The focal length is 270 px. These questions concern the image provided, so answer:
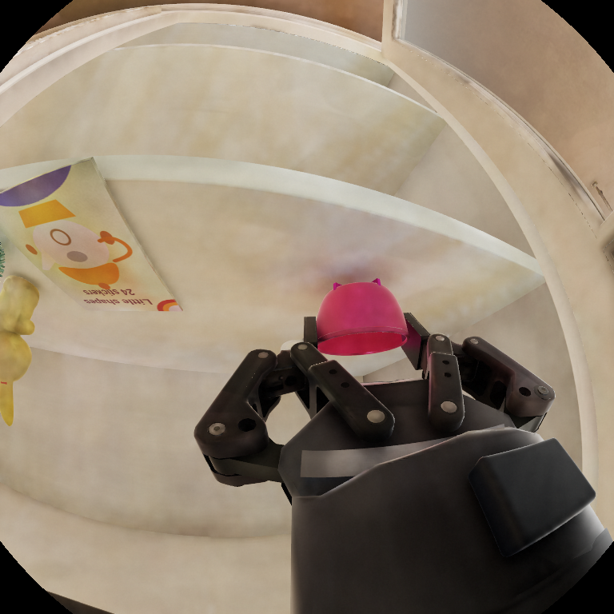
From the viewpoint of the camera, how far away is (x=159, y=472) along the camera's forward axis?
0.334 metres

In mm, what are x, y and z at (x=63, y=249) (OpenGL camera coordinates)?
(-149, 35, -112)

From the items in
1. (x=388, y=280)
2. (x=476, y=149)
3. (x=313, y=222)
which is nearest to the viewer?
(x=313, y=222)

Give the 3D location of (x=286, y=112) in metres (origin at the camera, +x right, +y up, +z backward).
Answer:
(-0.028, 0.271, -0.301)

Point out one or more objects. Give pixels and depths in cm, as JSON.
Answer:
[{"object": "pink cup", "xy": [356, 315], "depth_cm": 13.5}, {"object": "sticker book", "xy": [66, 227], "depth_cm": 9.8}]

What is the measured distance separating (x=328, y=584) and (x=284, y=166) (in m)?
0.459

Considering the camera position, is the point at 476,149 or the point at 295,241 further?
the point at 476,149

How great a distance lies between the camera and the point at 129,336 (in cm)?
26.0

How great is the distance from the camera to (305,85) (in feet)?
0.865

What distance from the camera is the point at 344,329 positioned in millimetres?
134

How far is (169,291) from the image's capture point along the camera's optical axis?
171 mm

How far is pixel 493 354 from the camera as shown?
0.104 metres

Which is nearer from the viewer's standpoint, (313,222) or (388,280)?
(313,222)

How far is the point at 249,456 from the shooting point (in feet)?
0.243

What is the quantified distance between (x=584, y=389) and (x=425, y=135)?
39.8cm

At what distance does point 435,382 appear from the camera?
85 mm

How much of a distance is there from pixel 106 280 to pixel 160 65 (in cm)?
29.9

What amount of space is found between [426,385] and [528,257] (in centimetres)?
18.1
